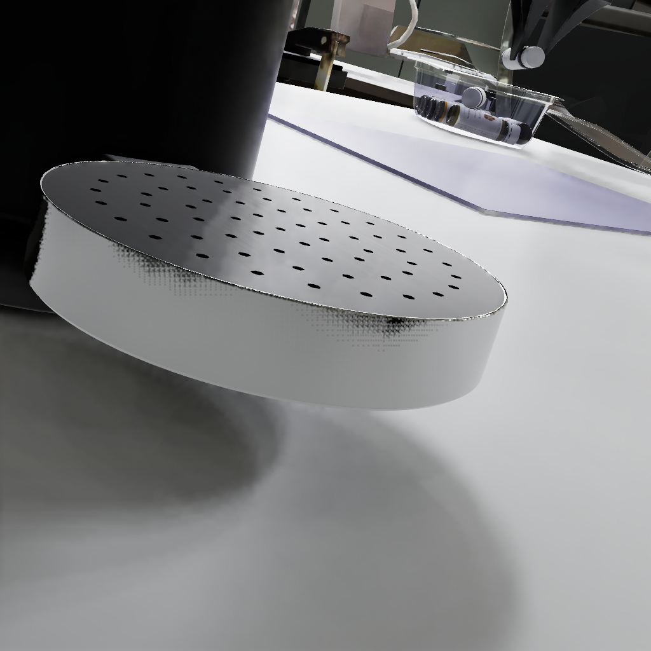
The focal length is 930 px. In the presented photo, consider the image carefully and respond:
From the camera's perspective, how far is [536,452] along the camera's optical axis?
0.201 m

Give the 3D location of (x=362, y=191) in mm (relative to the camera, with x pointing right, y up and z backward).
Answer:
(19, 68, -470)

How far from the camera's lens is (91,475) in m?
0.144

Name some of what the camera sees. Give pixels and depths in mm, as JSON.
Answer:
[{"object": "clear container", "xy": [490, 100], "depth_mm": 972}, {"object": "round perforated disc", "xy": [142, 326], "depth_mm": 137}, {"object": "purple mat", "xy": [483, 182], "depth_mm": 620}]

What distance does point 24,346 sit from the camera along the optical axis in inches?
7.22

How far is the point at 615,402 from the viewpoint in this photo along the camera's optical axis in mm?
250

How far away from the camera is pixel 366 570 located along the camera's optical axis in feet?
0.457

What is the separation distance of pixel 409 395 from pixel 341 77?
1.191m

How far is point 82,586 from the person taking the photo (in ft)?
0.388

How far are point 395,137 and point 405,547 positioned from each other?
641mm

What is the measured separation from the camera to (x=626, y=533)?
0.175m

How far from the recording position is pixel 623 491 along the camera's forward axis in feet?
0.636

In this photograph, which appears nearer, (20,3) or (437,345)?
(437,345)

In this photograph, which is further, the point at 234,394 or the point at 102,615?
the point at 234,394

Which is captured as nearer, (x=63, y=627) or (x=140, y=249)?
(x=63, y=627)

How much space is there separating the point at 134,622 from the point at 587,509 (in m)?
0.100

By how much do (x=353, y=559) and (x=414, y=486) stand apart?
0.105ft

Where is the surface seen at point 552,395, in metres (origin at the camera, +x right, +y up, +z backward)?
(0.059, -0.018, -0.241)
